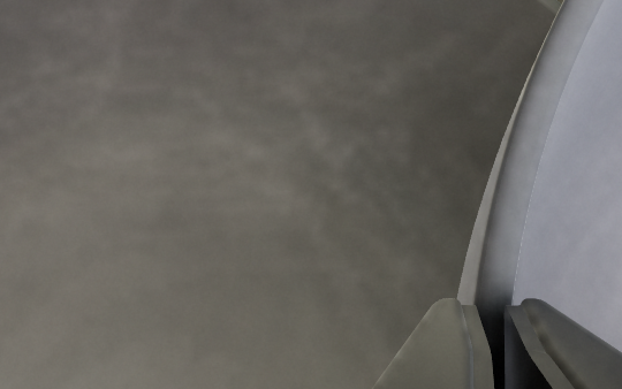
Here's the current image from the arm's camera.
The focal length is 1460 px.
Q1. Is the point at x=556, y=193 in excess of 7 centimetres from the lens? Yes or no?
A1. Yes.

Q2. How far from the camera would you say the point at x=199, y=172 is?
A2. About 28.1 centimetres.

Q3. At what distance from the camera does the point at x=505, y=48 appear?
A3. About 25.4 centimetres.

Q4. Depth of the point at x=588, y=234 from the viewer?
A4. About 16.0 centimetres.

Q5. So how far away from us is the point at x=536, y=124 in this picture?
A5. About 10.4 centimetres.

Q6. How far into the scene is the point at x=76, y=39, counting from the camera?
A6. About 26.3 centimetres.

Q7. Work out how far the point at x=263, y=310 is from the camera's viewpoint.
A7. About 28.0 centimetres.

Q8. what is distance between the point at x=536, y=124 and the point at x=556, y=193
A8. About 4.7 centimetres.

